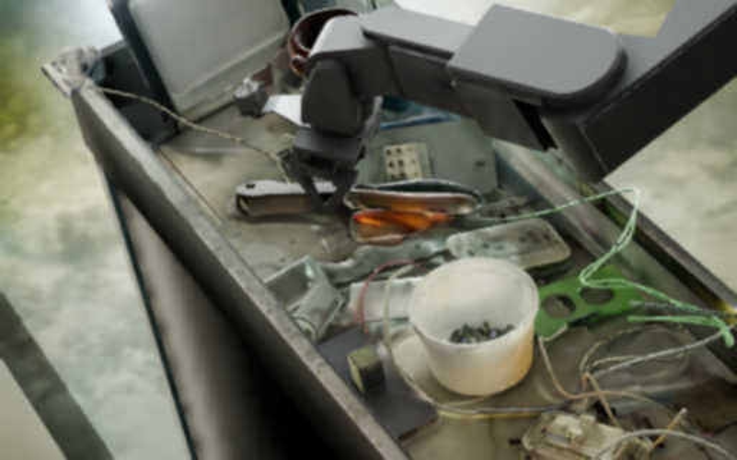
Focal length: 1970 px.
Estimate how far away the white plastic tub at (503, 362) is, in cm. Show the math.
Real size ≈ 13.0 cm
Edge pixels: (472, 257), (472, 395)
Size in the image = 395 - 257 = 138 px
Distance from the camera = focal length · real size / size in the image = 1970 · 13.0 / 138 = 185.6 cm
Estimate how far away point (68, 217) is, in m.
3.549
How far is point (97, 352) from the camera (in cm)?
326.7
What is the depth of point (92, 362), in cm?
325.0
